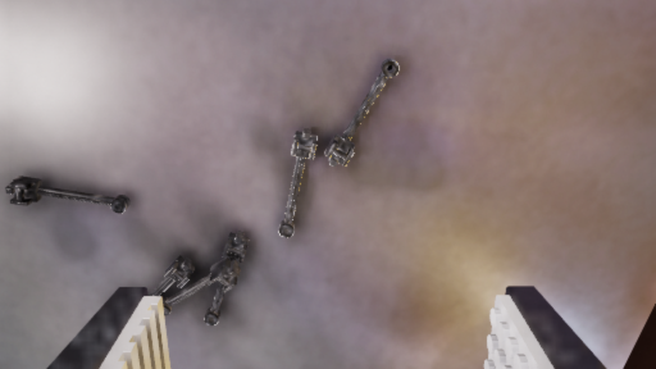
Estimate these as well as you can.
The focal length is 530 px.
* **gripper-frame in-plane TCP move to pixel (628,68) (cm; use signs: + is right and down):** (+13, -3)
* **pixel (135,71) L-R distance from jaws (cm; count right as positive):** -8
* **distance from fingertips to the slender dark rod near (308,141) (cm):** 14
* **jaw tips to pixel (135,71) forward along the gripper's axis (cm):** 14
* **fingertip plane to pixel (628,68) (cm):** 14
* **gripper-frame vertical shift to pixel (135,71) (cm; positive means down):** -3
